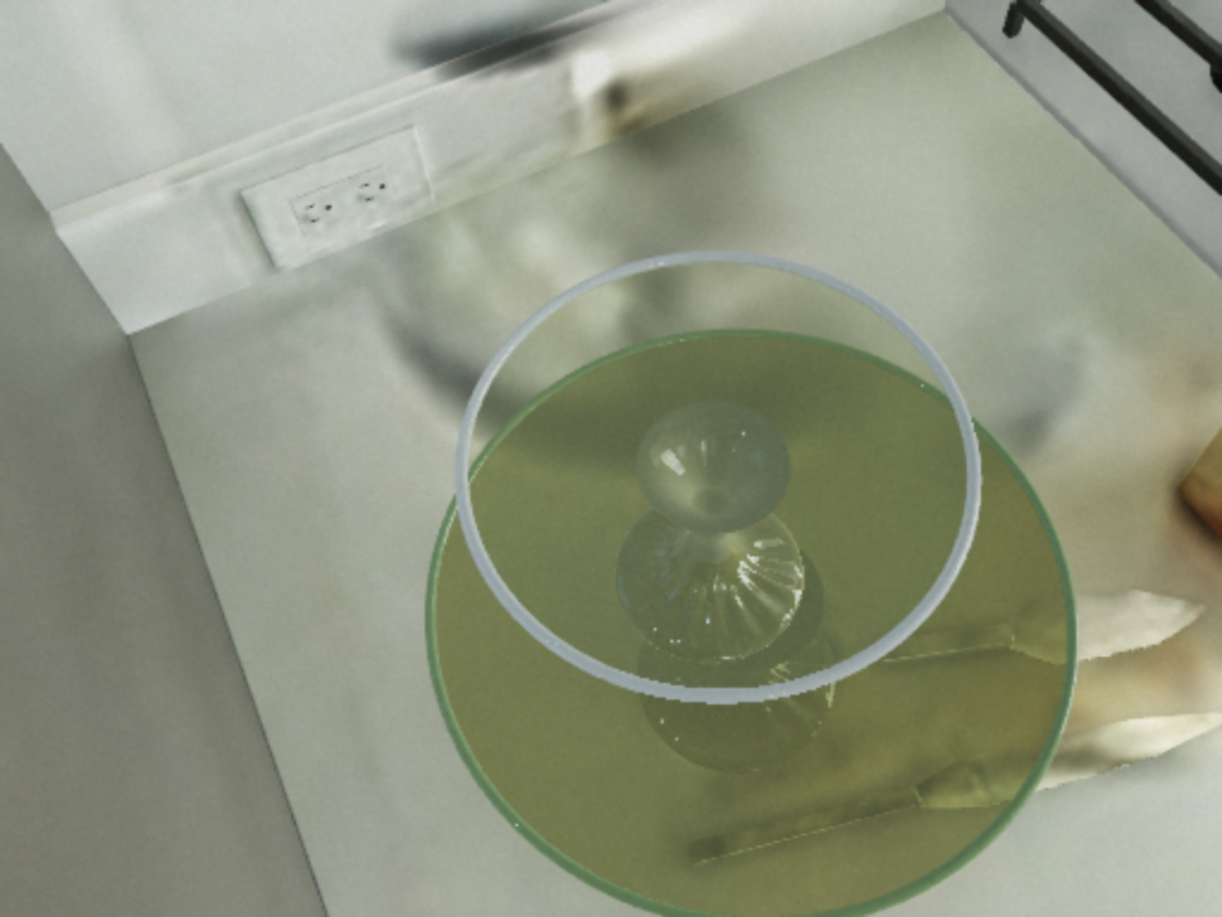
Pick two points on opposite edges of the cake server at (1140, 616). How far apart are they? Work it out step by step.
Physical span ≈ 3.2 cm
Opposite edges: (1137, 590), (1144, 646)
Span in pixels = √((1144 − 1137)² + (646 − 590)²) = 56 px
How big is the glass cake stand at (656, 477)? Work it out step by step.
Physical span ≈ 19.6 cm
Opposite edges: (456, 477), (980, 477)
Span in pixels = 980 − 456 = 524 px
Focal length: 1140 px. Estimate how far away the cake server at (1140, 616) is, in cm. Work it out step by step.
Distance = focal length × physical span / span in pixels = 1140 × 3.2 / 56 = 65.1 cm
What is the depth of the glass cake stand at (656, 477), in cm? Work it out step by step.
Distance = focal length × physical span / span in pixels = 1140 × 19.6 / 524 = 42.6 cm
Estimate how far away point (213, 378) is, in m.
0.750
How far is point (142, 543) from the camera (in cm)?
54.5
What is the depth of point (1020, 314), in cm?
74.1
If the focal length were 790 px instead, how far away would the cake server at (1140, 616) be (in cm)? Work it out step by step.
Distance = focal length × physical span / span in pixels = 790 × 3.2 / 56 = 45.1 cm
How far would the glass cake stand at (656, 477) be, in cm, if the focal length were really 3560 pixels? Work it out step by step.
Distance = focal length × physical span / span in pixels = 3560 × 19.6 / 524 = 133.2 cm
